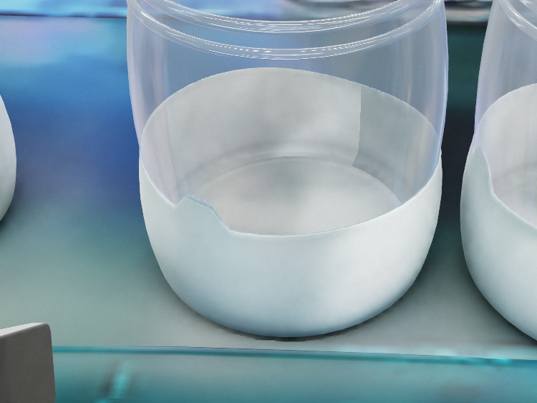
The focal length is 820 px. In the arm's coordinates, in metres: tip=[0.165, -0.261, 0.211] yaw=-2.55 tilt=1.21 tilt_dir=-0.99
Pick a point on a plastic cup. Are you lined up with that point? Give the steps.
Plastic cup: pixel (229, 26)
Spot straight below the gripper: below the picture
Gap right in the picture ~ -0.045 m
Gap up in the picture ~ 0.197 m
Picture right, in the arm's axes = (cos(yaw), sin(yaw)) = (cos(-2.55), sin(-2.55)) = (-0.830, -0.558)
Picture up, in the arm's axes = (-sin(yaw), cos(yaw)) = (0.558, -0.830)
Move = gap right * picture right + gap up * picture up = -0.045 * (-0.830, -0.558) + 0.197 * (0.558, -0.830) = (0.147, -0.138) m
Target = tip + move = (0.165, -0.261) + (0.147, -0.138) = (0.312, -0.399) m
Distance to move = sqrt(0.147**2 + (-0.138)**2) = 0.202 m
Lined up (within 0.02 m)? 0.202 >= 0.02, so no
